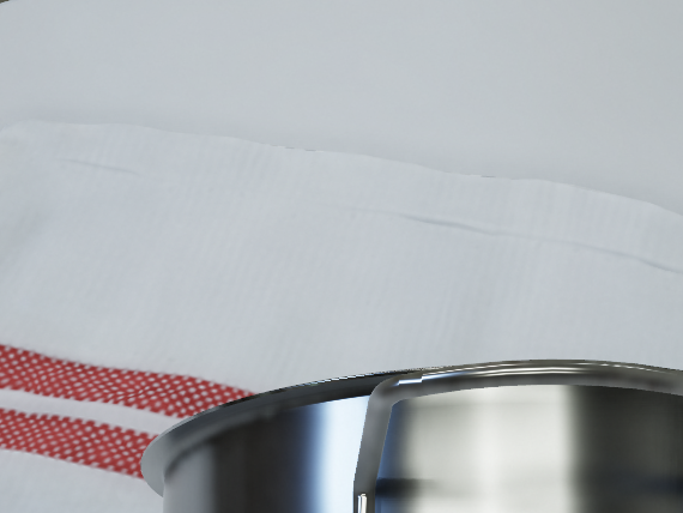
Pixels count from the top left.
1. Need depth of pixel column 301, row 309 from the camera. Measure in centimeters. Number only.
28.7
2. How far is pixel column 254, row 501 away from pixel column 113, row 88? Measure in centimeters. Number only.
20.0
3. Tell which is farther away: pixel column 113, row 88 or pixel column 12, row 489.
pixel column 113, row 88
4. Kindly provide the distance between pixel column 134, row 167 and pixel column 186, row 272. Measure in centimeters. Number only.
3.1
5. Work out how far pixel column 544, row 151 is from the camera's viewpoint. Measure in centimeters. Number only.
31.4
